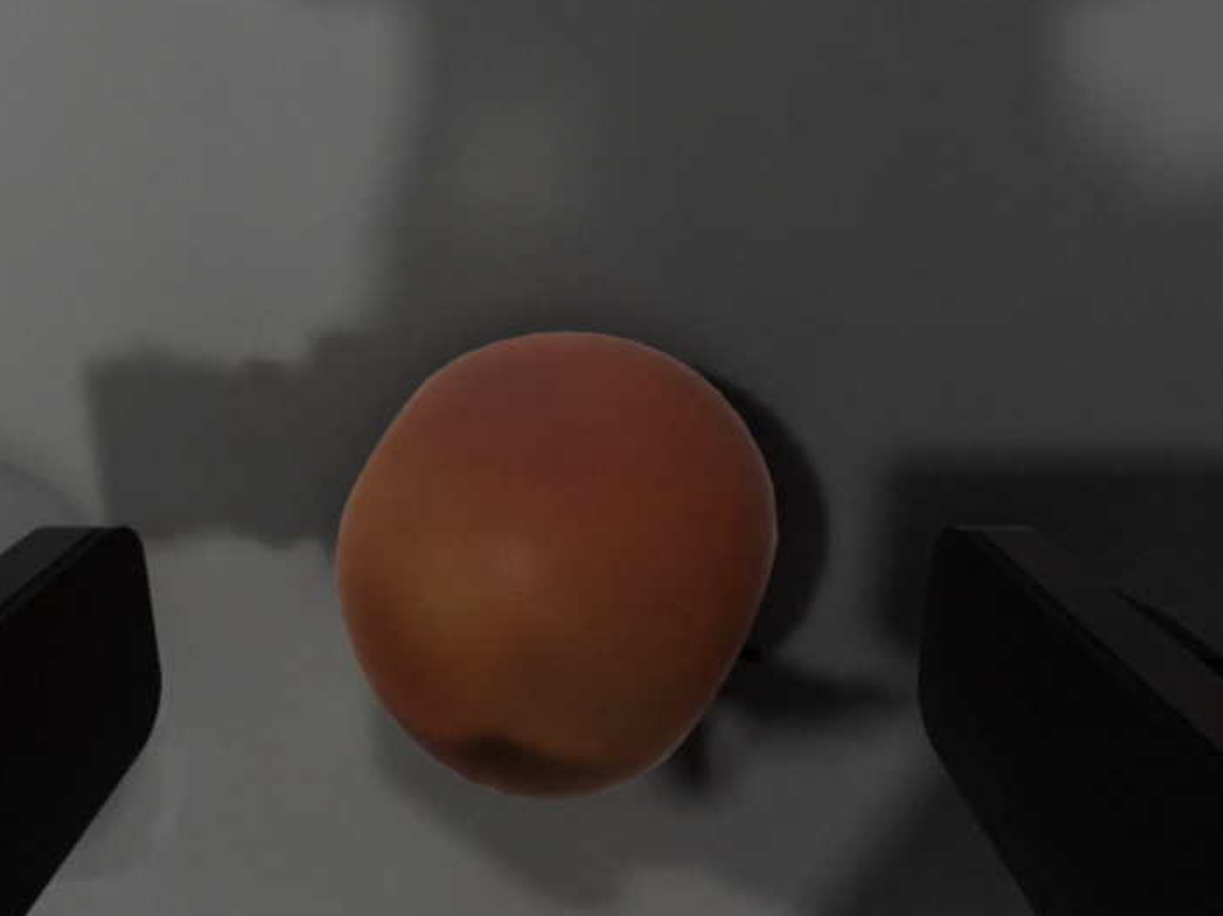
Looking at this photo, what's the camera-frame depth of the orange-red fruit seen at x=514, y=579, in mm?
The orange-red fruit seen at x=514, y=579 sits about 65 millimetres away.
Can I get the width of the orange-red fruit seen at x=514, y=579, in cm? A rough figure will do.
That'd be about 4 centimetres.
